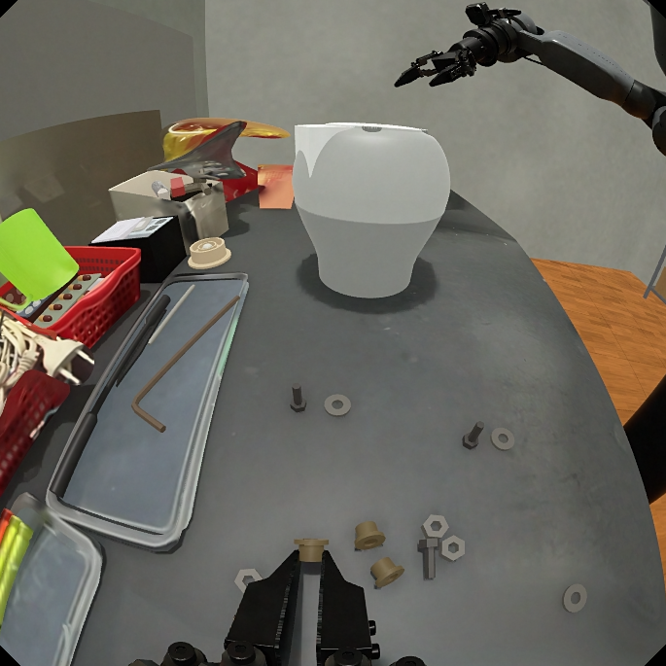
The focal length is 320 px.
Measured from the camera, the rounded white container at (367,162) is 0.187 meters away.
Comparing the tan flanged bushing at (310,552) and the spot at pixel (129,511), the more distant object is the spot at pixel (129,511).
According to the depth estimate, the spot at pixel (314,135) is 0.189 meters from the camera.
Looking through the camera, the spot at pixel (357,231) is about 0.220 meters away.
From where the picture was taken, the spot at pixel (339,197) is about 0.204 meters away.
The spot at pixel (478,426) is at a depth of 0.150 meters.
